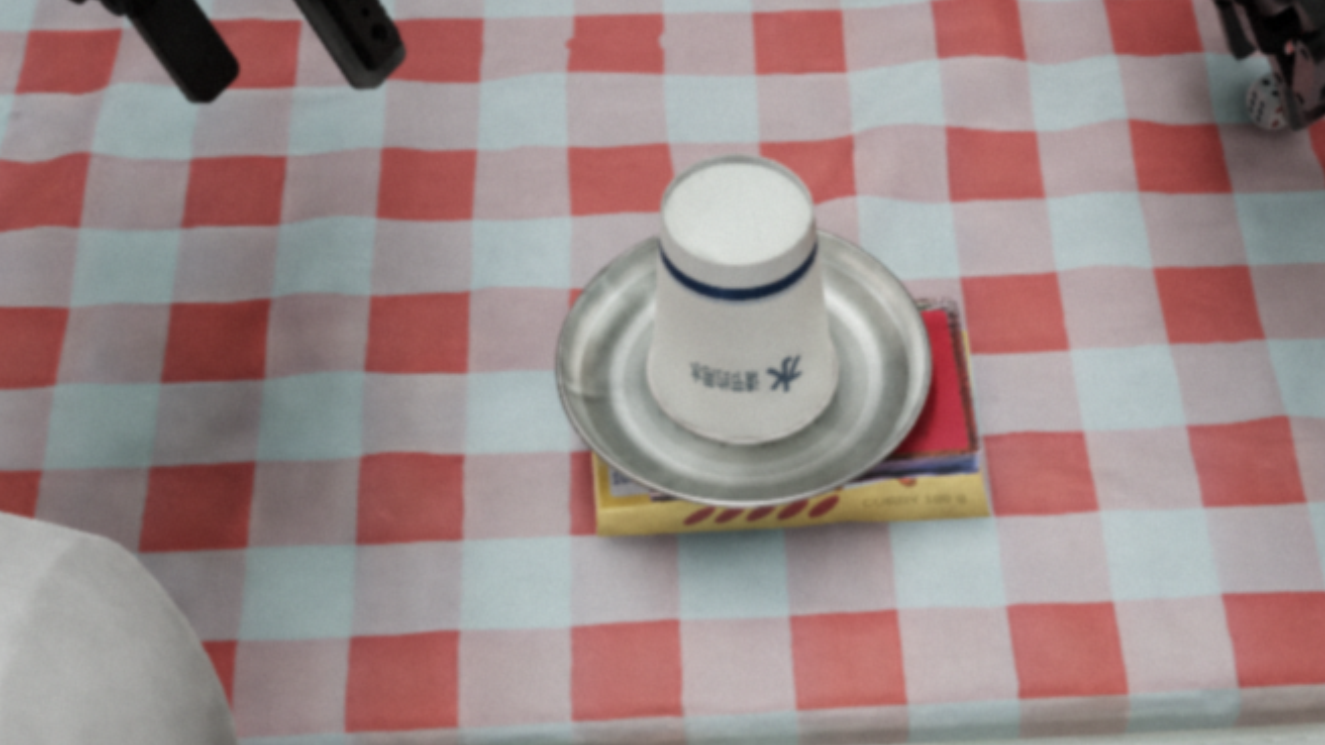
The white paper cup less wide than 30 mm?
No

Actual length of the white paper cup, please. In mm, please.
~105 mm

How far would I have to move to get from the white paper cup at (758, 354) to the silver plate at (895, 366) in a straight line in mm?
~72 mm

